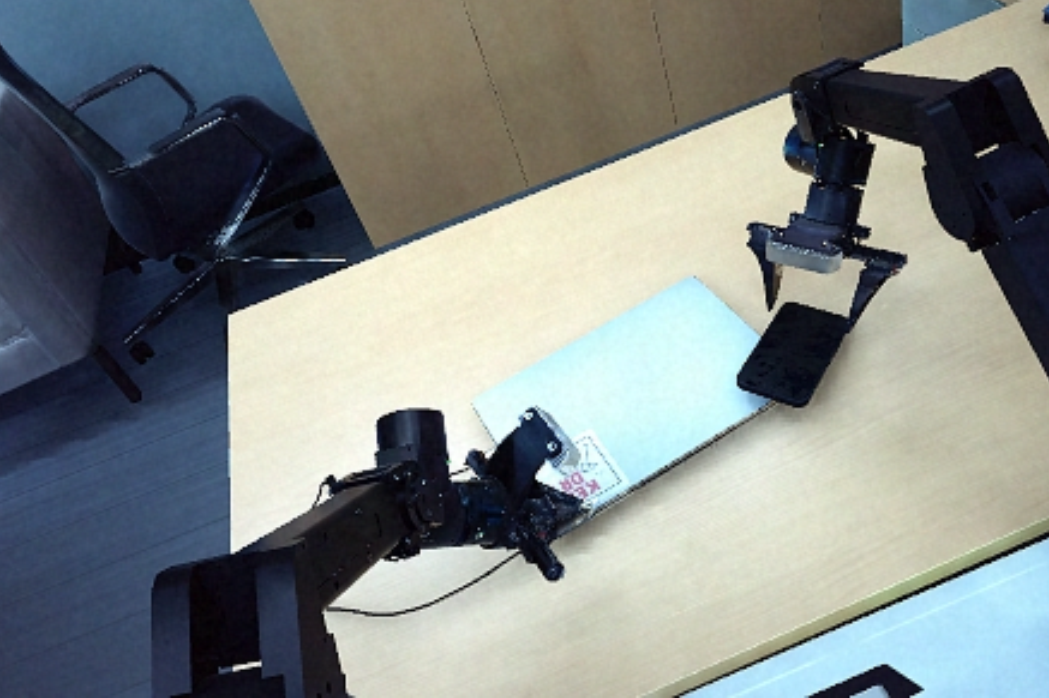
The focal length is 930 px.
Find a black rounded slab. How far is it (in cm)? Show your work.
Location: (771, 375)
Edges: (761, 336), (825, 370)
Apparent size = sqrt((825 - 761)^2 + (370 - 336)^2) = 72 px
Physical size: about 8.2 cm
Distance = focal length * physical size / apparent size = 930 * 8.2 / 72 = 105.9 cm
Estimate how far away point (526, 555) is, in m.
0.84
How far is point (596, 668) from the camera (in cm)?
85.6
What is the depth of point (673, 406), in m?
1.03
